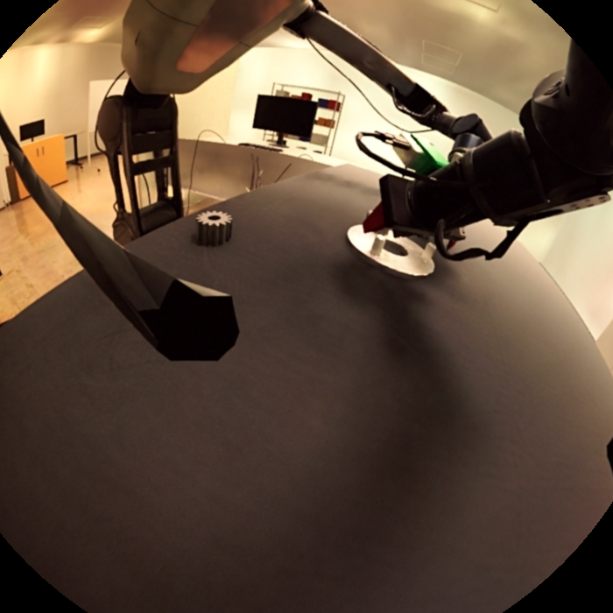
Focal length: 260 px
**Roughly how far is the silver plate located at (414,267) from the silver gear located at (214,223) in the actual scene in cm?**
25.4 centimeters.

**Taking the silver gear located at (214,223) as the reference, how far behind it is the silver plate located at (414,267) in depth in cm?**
6.4 centimeters.

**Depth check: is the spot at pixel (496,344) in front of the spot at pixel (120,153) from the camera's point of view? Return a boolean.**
True

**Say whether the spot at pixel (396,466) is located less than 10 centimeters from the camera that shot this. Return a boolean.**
False

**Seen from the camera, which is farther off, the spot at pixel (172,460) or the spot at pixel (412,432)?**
The spot at pixel (412,432).

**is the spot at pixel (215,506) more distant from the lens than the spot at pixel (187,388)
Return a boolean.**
False

